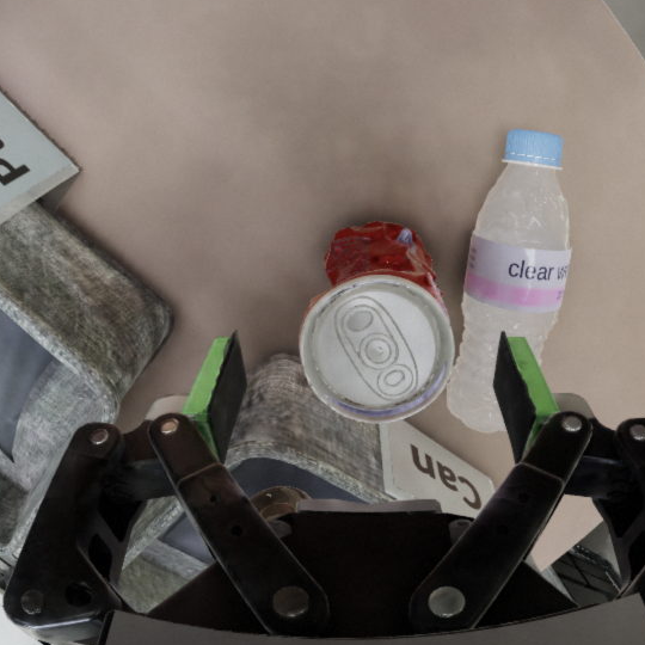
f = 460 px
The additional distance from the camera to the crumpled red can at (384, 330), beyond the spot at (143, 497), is 32 millimeters.
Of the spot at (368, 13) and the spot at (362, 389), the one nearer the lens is the spot at (362, 389).
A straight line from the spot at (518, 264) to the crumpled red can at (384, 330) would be 102 millimeters long.
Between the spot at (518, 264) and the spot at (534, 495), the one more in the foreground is the spot at (534, 495).
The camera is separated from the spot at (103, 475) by 99 millimeters.
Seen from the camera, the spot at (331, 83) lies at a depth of 212 millimeters.
